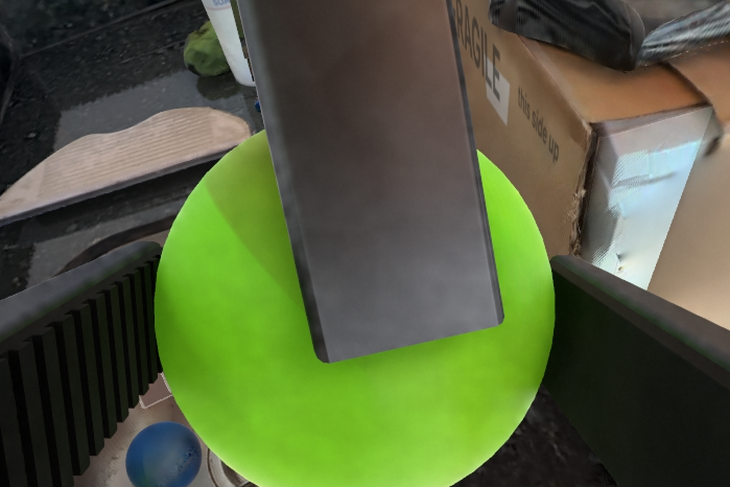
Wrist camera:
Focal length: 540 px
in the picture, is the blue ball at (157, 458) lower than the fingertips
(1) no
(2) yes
2
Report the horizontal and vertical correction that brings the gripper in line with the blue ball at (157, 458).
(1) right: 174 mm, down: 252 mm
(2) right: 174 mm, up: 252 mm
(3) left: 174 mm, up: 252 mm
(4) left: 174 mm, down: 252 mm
4
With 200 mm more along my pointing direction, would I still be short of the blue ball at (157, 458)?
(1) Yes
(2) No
1
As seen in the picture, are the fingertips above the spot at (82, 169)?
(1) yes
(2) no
2
